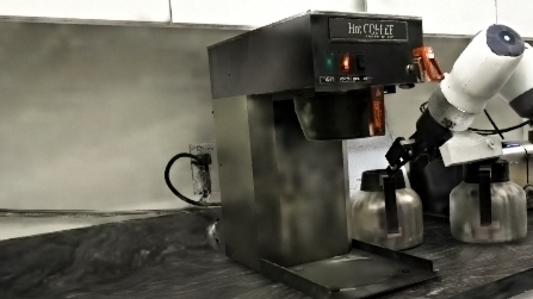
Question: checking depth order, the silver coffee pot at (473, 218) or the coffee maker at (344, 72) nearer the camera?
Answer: the coffee maker

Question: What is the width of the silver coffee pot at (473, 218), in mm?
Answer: 157 mm

